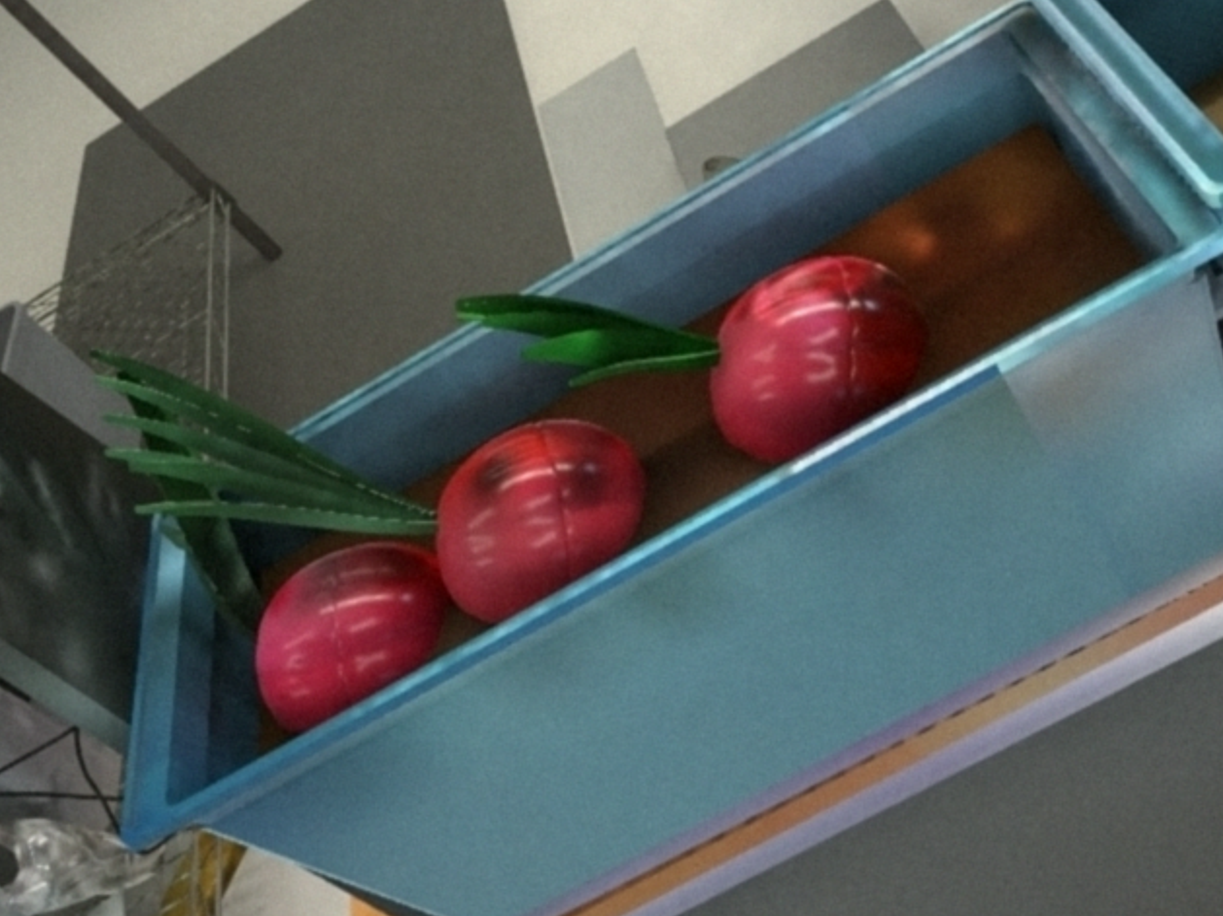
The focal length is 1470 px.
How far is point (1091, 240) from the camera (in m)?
0.32
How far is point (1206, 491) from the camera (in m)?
0.34
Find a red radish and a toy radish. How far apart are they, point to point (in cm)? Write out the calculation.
Red radish: pixel (498, 547), depth ≈ 32.8 cm
Toy radish: pixel (842, 354), depth ≈ 31.7 cm
Difference in the image plane ≈ 8.7 cm
Depth difference = 32.8 − 31.7 = 1.1 cm
Straight-line distance = √(difference in the image plane² + depth difference²) = √(8.7² + 1.1²) = 8.8 cm
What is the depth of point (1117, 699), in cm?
46.8
